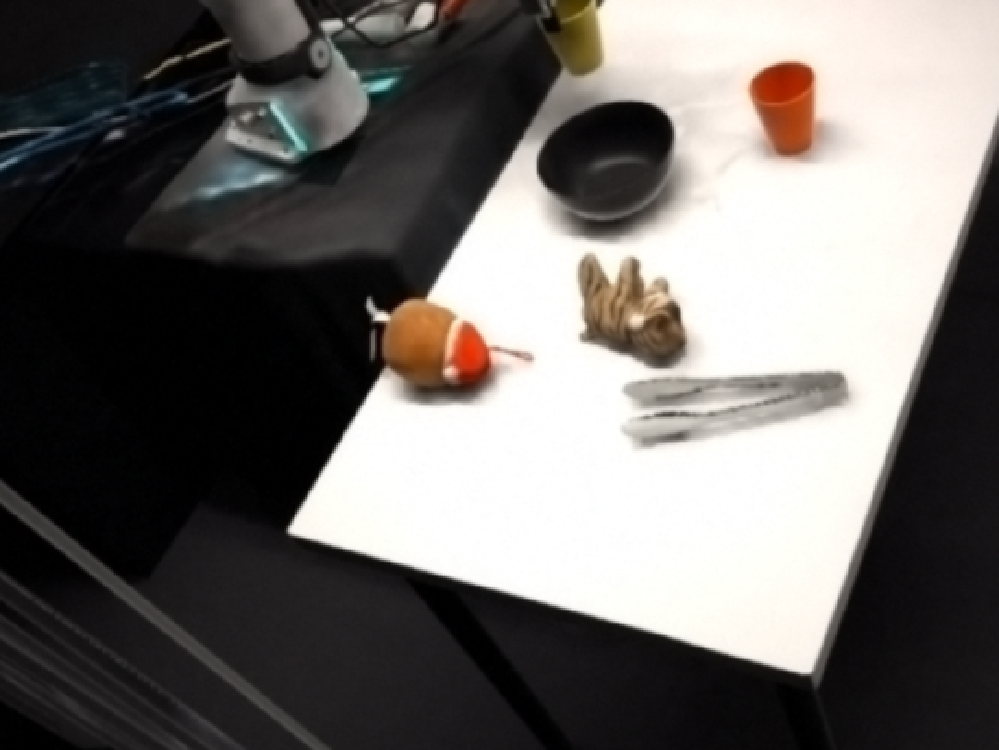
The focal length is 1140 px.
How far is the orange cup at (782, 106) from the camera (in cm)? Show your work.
Real size ≈ 10.4 cm
Endpoints: (782, 63), (782, 155)
Size in the image = 155 − 63 = 92 px
Distance from the camera = focal length × real size ÷ size in the image = 1140 × 10.4 ÷ 92 = 128.9 cm
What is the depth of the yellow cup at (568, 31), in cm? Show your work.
Real size ≈ 6.8 cm
Endpoints: (544, 36), (599, 26)
Size in the image = √((599 − 544)² + (36 − 26)²) = 56 px
Distance from the camera = focal length × real size ÷ size in the image = 1140 × 6.8 ÷ 56 = 138.4 cm
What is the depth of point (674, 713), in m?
1.808
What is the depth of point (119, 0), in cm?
227.3
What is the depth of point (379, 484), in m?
1.265
